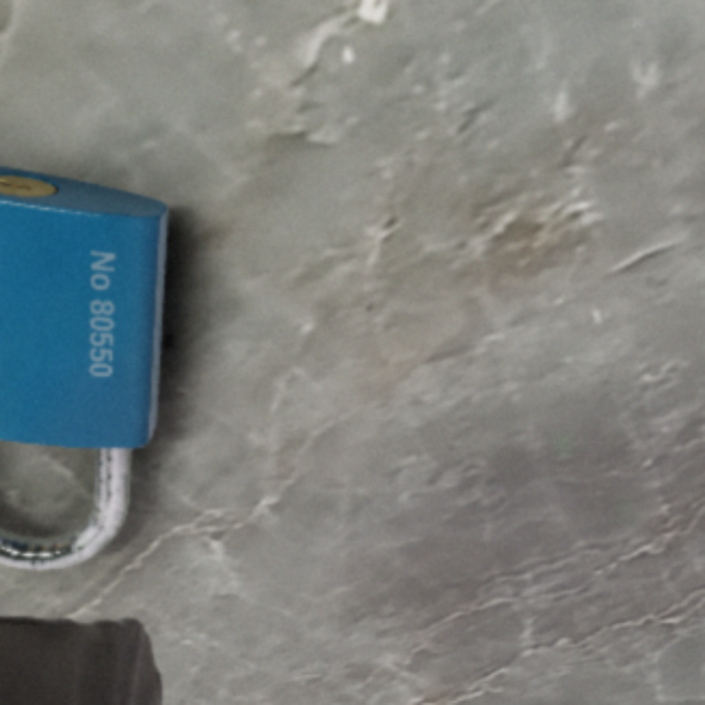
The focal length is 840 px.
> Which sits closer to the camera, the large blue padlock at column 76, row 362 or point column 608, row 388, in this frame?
The large blue padlock at column 76, row 362, by the look of it.
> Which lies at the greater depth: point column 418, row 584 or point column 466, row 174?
I think point column 418, row 584.
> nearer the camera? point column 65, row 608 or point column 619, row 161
The closer one is point column 619, row 161.
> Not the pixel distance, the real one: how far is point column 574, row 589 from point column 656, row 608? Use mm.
Around 19 mm.
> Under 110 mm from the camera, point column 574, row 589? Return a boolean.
False
